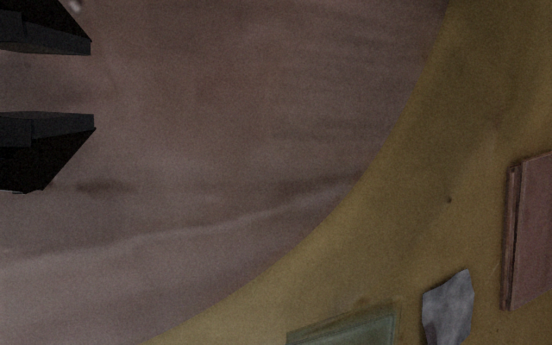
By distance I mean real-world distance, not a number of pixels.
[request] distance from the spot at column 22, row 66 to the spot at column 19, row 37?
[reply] 10.5 cm
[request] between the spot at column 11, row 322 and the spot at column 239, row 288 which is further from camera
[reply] the spot at column 239, row 288
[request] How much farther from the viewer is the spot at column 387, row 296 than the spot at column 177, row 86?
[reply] 13.5 cm
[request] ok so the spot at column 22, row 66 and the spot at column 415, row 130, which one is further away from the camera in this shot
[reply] the spot at column 415, row 130
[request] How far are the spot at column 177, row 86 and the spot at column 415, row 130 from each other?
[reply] 21.2 cm
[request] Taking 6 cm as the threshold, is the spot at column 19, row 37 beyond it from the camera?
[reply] yes
